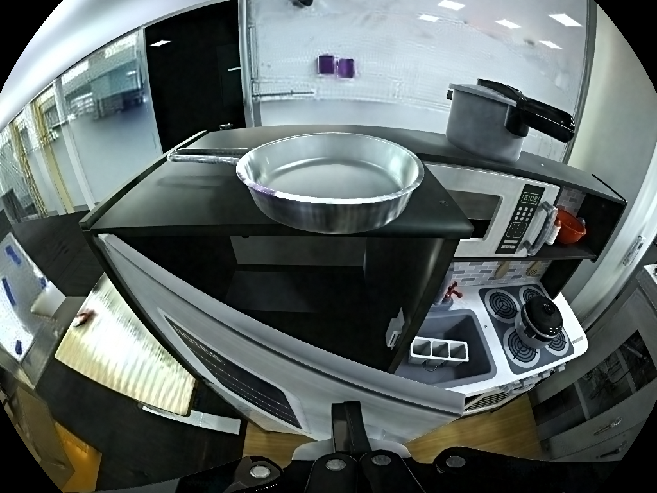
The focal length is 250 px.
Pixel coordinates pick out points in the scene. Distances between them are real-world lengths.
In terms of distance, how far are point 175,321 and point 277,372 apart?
9.9 cm

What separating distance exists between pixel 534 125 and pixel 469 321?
1.511 ft

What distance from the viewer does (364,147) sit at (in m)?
0.197

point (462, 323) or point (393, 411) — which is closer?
point (393, 411)

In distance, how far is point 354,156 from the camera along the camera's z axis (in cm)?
20.5

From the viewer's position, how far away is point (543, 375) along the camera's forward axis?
15.84 inches

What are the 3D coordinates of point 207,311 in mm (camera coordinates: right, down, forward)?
(-55, 29, 102)

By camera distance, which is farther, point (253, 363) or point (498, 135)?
point (498, 135)

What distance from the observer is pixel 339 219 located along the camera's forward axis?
122 millimetres

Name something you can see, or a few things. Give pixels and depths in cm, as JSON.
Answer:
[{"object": "black lid", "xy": [540, 311], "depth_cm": 41.4}, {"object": "silver frying pan", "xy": [353, 173], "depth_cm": 19.2}, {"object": "grey pot", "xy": [503, 139], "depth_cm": 23.8}, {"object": "light grey door", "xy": [238, 354], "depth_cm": 11.8}]

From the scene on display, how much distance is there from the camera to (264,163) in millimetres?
179

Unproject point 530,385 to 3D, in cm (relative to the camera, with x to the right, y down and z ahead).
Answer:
(54.9, 37.8, 44.6)

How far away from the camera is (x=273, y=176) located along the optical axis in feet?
0.615

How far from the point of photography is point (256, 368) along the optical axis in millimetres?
121

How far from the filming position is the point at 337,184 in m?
0.177

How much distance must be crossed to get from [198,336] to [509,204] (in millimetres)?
402

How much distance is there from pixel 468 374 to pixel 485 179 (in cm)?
44.4
